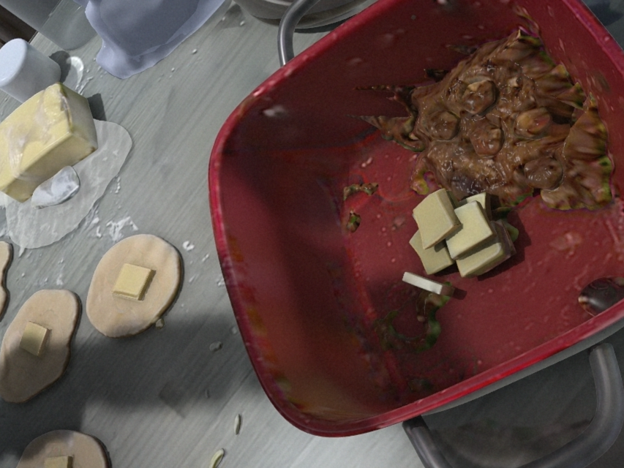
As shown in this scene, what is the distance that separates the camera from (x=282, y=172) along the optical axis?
51.8 centimetres

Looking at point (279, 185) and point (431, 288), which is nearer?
point (431, 288)

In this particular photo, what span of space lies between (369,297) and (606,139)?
17.8cm

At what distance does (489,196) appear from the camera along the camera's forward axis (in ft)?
1.522

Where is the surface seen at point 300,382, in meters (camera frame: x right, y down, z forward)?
(-0.007, 0.085, 0.411)

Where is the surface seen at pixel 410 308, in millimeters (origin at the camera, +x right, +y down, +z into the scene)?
(64, 49, 473)

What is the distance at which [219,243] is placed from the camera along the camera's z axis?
0.451 m

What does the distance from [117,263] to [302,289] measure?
0.227 metres

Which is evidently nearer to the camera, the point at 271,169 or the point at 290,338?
the point at 290,338

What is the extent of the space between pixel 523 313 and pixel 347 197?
0.157 metres

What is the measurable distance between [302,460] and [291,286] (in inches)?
4.64

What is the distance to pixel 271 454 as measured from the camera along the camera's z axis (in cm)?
49.4

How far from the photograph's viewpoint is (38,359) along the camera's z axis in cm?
64.0

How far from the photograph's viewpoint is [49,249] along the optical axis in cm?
69.7

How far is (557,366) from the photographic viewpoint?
42.2 centimetres

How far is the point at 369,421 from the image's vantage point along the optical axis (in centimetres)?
35.9

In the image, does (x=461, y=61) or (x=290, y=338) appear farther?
(x=461, y=61)
